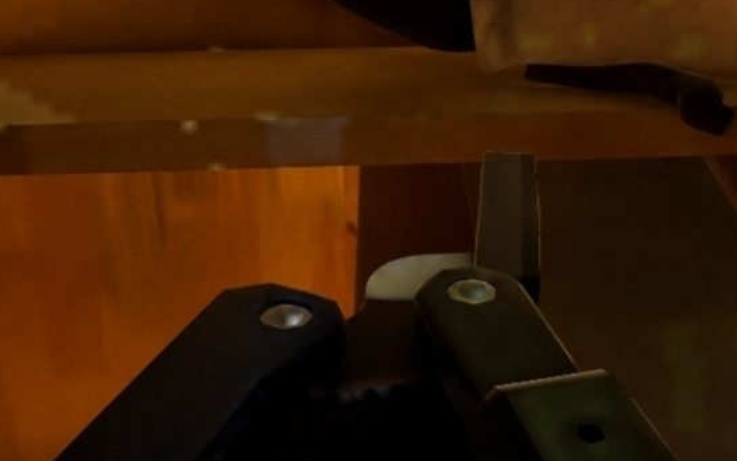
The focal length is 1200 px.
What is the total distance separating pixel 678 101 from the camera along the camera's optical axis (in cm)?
36.6

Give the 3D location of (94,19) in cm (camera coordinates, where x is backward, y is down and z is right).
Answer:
(-43.3, -7.4, -9.6)

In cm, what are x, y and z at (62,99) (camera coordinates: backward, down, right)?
(-39.9, -4.3, -9.8)

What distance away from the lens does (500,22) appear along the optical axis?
1.269 ft

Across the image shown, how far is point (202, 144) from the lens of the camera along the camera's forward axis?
1.254ft

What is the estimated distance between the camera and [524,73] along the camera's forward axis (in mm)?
408

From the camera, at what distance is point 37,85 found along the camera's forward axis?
411 millimetres

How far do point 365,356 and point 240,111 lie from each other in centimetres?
27.1

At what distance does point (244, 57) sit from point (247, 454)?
0.320 meters

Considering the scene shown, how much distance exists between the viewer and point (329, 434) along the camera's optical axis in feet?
0.392

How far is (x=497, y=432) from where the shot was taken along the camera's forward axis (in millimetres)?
97

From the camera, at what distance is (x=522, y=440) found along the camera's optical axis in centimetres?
9.3

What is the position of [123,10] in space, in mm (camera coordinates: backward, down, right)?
(-431, -78, -86)

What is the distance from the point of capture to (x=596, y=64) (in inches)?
15.58

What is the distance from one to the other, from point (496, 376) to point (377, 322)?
2.3 cm
